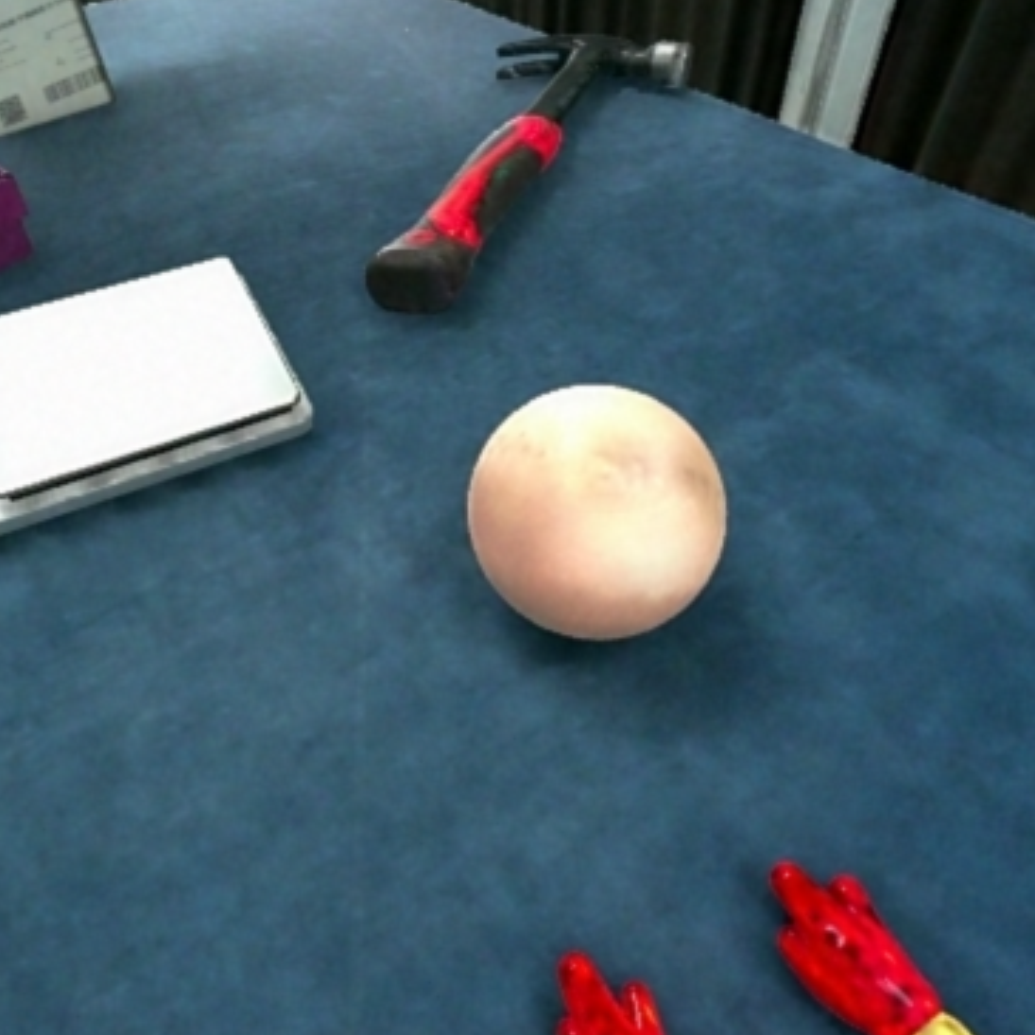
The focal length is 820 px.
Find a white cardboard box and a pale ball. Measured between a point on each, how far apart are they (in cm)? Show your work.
White cardboard box: at (21, 35), depth ≈ 45.6 cm
Pale ball: at (579, 472), depth ≈ 17.8 cm
Difference across the image ≈ 34.7 cm
Depth difference = 45.6 - 17.8 = 27.8 cm
Distance = √(difference across the image² + depth difference²) = √(34.7² + 27.8²) = 44.5 cm
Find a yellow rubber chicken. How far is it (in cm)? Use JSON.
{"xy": [846, 957], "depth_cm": 14.7}
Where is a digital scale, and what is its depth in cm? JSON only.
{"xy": [160, 392], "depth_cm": 27.0}
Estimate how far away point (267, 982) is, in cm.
16.0
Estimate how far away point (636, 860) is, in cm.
17.3
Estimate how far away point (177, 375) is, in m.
0.276
